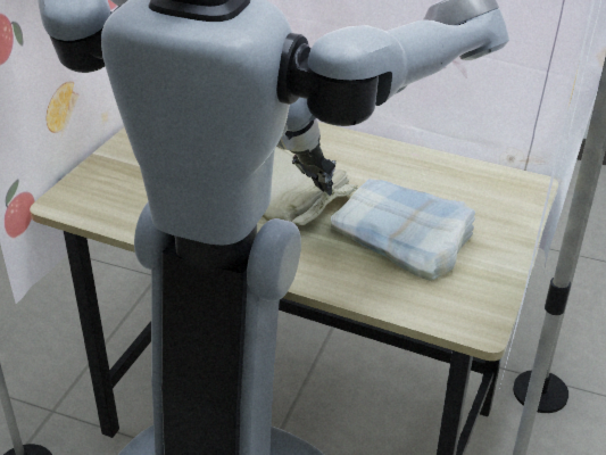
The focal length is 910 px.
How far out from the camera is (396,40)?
1.324m

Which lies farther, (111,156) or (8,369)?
(8,369)

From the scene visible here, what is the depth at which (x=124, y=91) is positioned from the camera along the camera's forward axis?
4.349 feet

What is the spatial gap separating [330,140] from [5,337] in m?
1.200

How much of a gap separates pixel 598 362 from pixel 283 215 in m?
1.246

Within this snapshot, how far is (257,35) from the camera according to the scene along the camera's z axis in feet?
4.140

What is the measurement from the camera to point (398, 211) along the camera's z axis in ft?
6.057

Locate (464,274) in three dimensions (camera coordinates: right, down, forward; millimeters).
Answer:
(316, 92, 1783)

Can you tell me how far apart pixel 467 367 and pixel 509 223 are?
0.359m

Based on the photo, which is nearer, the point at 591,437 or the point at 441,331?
the point at 441,331

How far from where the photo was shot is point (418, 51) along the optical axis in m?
1.375

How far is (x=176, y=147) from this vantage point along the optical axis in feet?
4.418

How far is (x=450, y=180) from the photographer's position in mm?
2040

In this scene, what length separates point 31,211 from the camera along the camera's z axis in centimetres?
193.4

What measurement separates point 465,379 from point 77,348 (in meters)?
1.331

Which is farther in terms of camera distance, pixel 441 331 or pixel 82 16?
pixel 441 331

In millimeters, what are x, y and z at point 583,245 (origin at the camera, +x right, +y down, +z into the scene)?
(941, 59, 3059)

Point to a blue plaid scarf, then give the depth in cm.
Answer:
[441, 225], 180.1 cm
